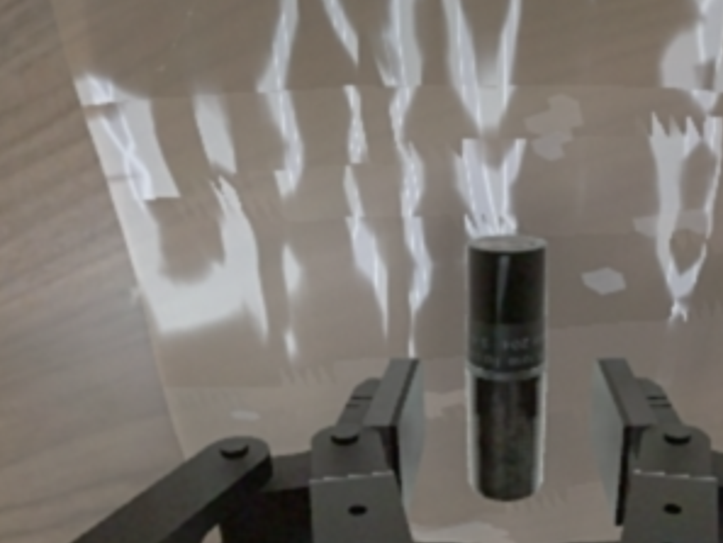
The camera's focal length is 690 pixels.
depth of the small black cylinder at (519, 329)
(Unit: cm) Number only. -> 14.5
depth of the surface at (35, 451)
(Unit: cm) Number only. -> 20.5
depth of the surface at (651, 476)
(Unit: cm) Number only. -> 8.7
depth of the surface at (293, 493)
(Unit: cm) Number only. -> 11.1
